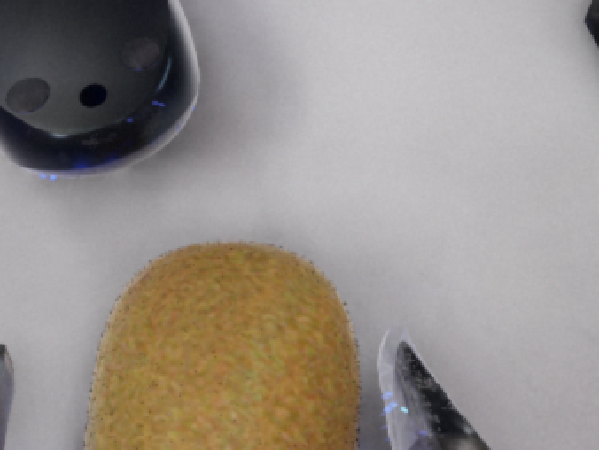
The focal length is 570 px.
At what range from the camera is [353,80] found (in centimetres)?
17.1

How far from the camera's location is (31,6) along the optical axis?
120mm

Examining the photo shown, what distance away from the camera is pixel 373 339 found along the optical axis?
0.15 m

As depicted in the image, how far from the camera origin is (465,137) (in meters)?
0.17

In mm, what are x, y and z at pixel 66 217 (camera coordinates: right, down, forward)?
(-64, -3, 150)

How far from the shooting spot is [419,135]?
6.68 inches

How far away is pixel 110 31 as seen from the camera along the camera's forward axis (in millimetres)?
118

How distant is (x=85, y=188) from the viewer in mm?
152

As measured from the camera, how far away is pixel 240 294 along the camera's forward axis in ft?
0.33

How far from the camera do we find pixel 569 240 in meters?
0.17

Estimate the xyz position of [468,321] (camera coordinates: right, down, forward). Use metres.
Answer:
(0.042, 0.023, 0.160)

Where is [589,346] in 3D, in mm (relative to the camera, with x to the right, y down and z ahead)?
(71, 28, 163)
